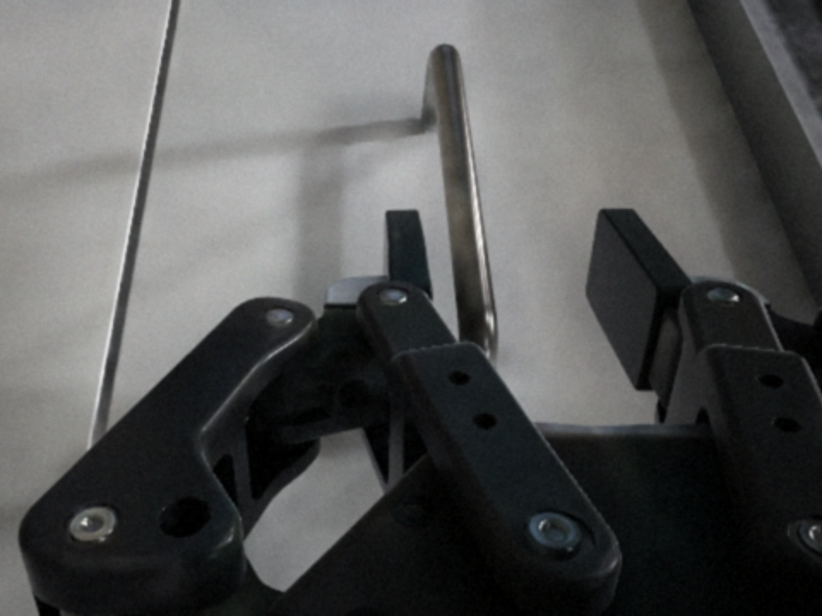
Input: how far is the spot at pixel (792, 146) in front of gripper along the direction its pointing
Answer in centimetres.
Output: Around 4.9 cm.
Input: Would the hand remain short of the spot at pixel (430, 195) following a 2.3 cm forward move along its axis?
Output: Yes.
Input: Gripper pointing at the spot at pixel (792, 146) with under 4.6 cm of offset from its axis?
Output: No.
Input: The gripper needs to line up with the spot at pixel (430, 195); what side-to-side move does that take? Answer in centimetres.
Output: 1.2 cm to the left.
